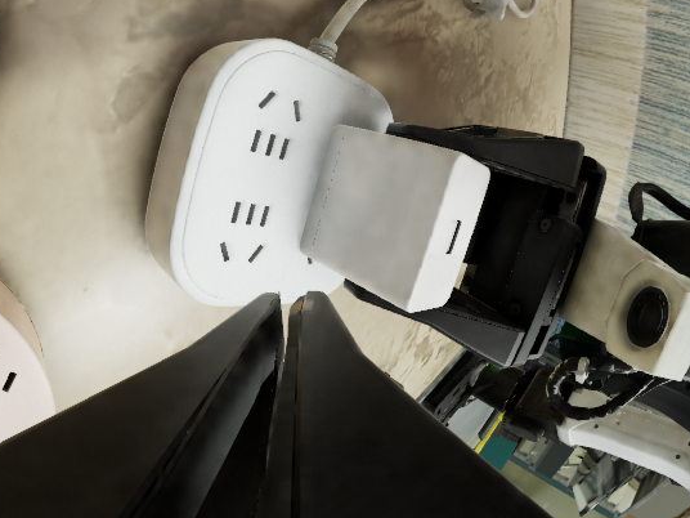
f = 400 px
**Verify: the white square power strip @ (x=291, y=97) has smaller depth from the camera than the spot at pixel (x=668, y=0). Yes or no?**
yes

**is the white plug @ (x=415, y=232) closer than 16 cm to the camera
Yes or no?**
yes

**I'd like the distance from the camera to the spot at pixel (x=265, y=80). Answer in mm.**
118 mm

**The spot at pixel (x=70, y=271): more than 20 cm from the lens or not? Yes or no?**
no

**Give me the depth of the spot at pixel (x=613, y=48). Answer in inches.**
16.4 in

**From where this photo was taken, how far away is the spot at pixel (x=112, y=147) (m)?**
0.117 m

